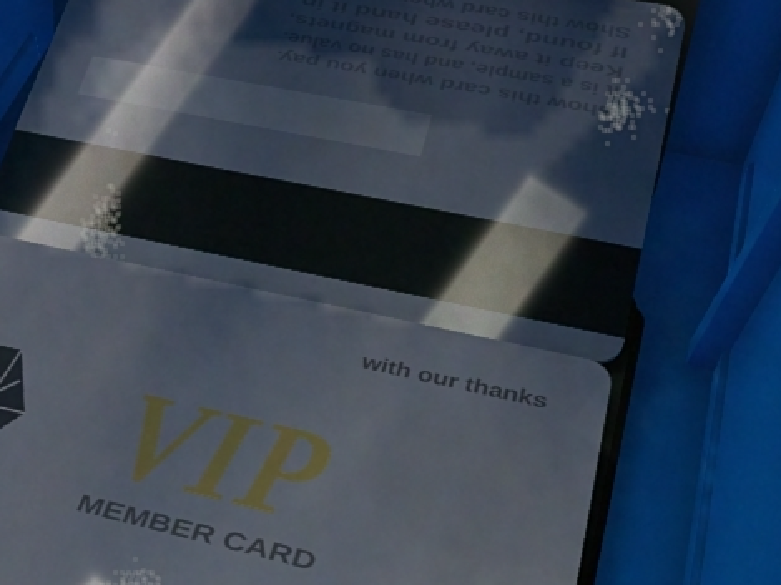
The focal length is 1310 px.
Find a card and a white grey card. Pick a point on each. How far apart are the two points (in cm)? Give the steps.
Card: pixel (201, 522), depth ~ 14.6 cm
White grey card: pixel (218, 85), depth ~ 18.1 cm
Offset across the image ~ 5.5 cm
Depth offset = 18.1 - 14.6 = 3.5 cm
Distance = sqrt(offset across the image**2 + depth offset**2) = sqrt(5.5**2 + 3.5**2) = 6.5 cm
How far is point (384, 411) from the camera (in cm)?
15.4
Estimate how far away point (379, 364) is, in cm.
15.9
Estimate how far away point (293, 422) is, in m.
0.154
